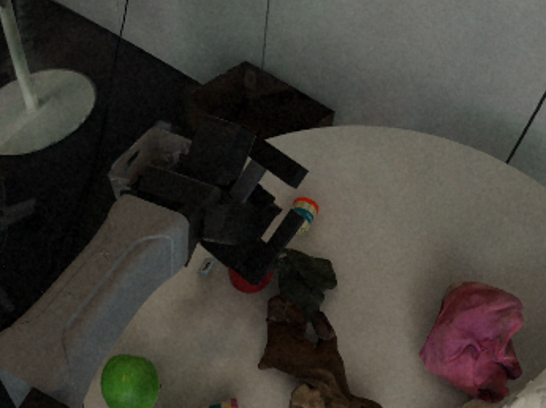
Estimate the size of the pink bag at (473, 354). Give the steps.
Real size: about 15.8 cm
Opposite edges: (459, 390), (501, 289)
Size in pixels = sqrt((501 - 459)^2 + (390 - 289)^2) = 109 px
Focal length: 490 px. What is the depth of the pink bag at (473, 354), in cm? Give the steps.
Depth = focal length * real size / size in pixels = 490 * 15.8 / 109 = 71.0 cm
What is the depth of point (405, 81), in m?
1.509
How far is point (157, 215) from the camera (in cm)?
36.1
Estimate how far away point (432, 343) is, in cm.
66.6
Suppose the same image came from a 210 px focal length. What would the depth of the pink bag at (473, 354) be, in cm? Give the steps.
Depth = focal length * real size / size in pixels = 210 * 15.8 / 109 = 30.4 cm
